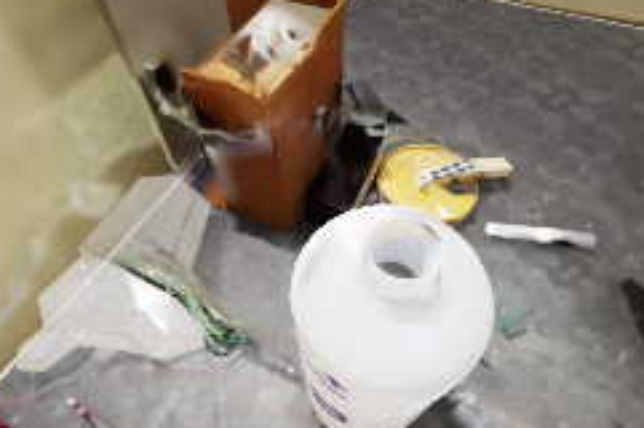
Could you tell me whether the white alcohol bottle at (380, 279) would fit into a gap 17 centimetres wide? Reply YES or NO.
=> YES
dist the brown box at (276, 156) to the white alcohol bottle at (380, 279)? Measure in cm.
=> Around 18.5 centimetres.
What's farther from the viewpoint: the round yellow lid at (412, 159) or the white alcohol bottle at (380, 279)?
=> The more distant is the round yellow lid.
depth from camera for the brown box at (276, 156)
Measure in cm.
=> Looks like 31.4 centimetres.
